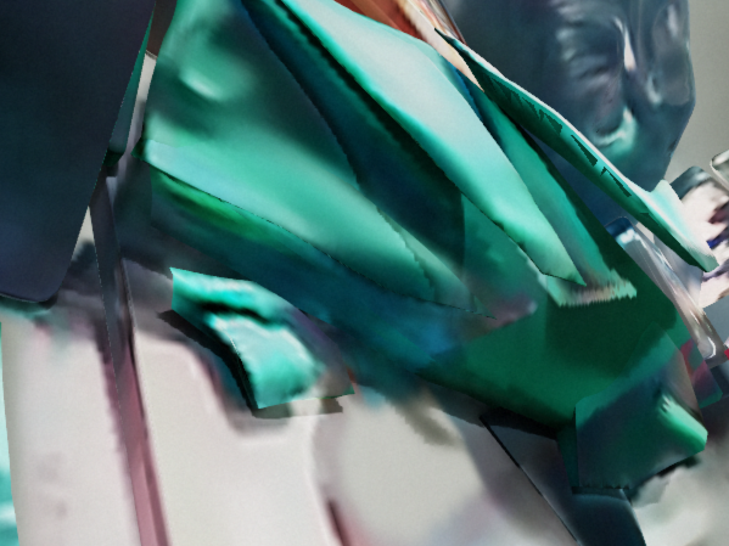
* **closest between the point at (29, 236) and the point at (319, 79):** point at (29, 236)
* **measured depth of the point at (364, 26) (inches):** 9.4
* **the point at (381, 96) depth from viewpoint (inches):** 8.1
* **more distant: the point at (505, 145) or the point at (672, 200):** point at (672, 200)
